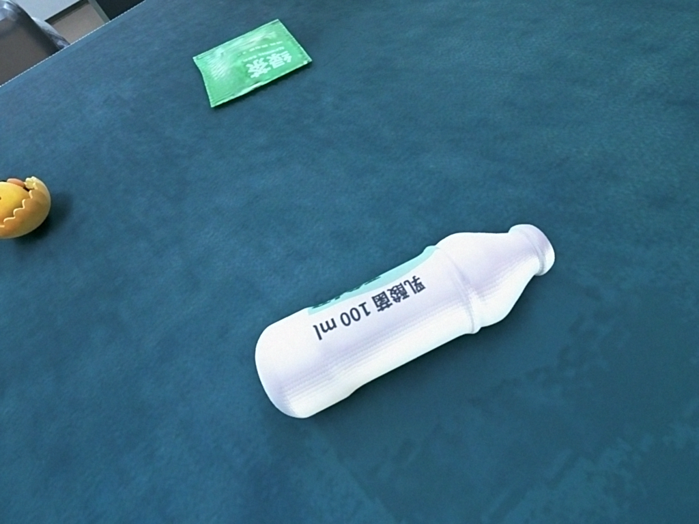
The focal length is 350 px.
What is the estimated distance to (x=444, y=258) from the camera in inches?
4.92

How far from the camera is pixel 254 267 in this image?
189mm

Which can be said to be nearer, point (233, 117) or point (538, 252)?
point (538, 252)

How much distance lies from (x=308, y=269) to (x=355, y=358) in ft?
0.23

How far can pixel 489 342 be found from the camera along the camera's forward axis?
0.14 m

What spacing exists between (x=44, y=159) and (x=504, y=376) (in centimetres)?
37.7

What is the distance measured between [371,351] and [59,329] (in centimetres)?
18.8

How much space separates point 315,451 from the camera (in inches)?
5.41

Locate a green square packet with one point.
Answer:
(277, 52)

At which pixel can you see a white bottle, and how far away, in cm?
(292, 377), 11.7 cm

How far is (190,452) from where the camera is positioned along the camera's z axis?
0.15 meters

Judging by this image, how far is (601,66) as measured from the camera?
20.9cm

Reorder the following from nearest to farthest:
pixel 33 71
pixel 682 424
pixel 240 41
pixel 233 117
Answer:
pixel 682 424 < pixel 233 117 < pixel 240 41 < pixel 33 71

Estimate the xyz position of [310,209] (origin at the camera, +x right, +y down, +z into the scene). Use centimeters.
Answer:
(-2.3, -3.0, 20.1)

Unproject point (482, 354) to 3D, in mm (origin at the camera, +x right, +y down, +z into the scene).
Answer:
(55, 38, 142)

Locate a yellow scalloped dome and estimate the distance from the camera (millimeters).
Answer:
(39, 196), 229 millimeters

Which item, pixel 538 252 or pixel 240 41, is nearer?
pixel 538 252

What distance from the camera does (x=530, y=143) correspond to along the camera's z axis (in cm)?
19.1

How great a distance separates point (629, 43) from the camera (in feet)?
0.70

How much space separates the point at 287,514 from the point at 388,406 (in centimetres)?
5.4
